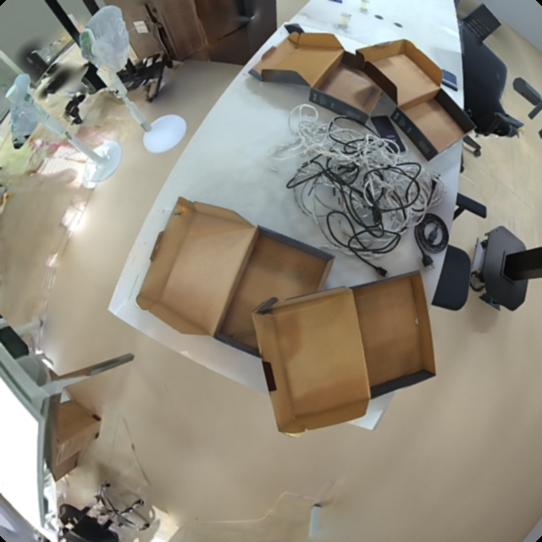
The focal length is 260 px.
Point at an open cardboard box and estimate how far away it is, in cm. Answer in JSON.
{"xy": [212, 243], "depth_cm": 75.8}
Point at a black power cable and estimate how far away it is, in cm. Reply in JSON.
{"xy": [423, 238], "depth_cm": 78.0}
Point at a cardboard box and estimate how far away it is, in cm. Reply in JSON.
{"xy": [437, 109], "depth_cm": 84.1}
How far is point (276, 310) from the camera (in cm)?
69.0
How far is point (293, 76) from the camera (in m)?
0.761
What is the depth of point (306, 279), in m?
0.781
